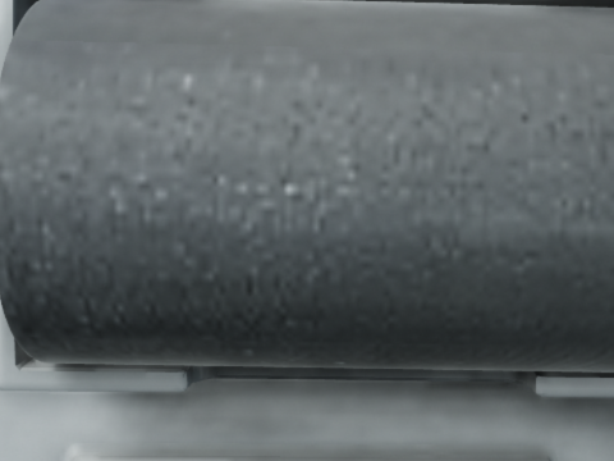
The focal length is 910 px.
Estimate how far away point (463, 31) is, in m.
0.07
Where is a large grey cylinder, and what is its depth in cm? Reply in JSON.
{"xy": [349, 204], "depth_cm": 6.8}
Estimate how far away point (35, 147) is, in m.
0.07
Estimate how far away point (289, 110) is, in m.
0.07
